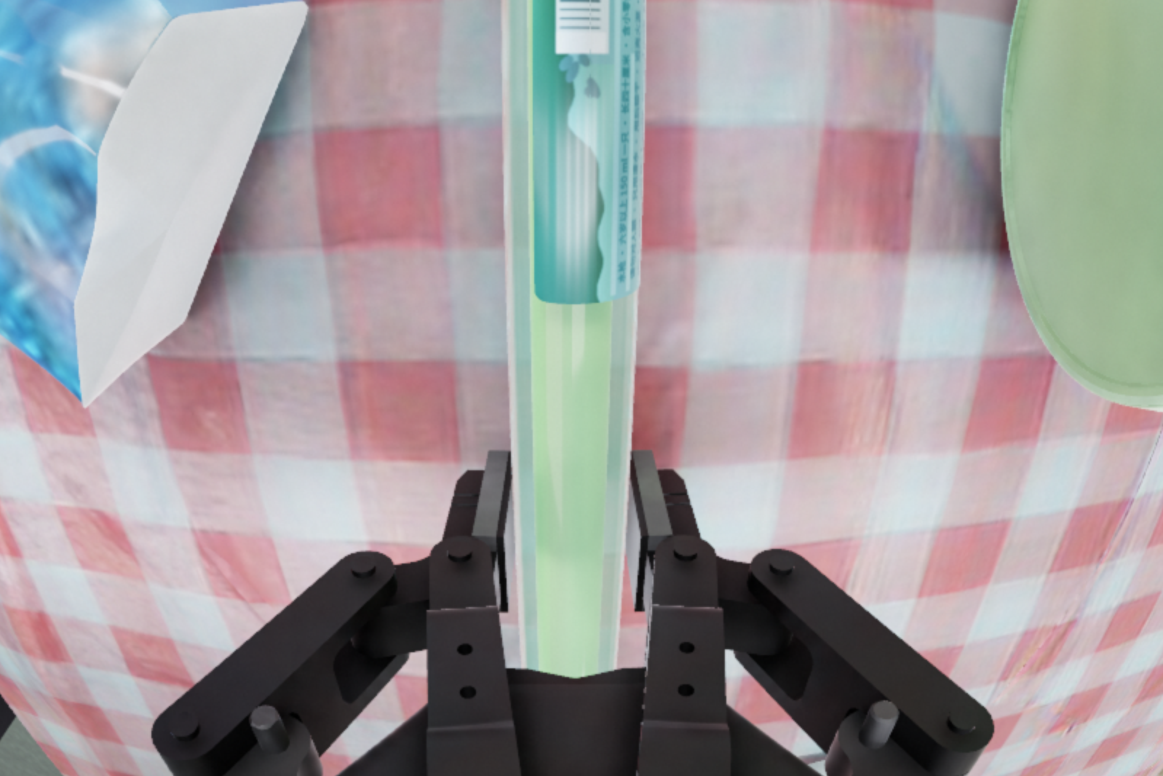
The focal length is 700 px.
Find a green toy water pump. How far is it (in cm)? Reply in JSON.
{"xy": [578, 478], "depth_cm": 14.5}
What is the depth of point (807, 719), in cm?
10.9
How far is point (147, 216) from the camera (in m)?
0.121
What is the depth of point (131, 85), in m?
0.102
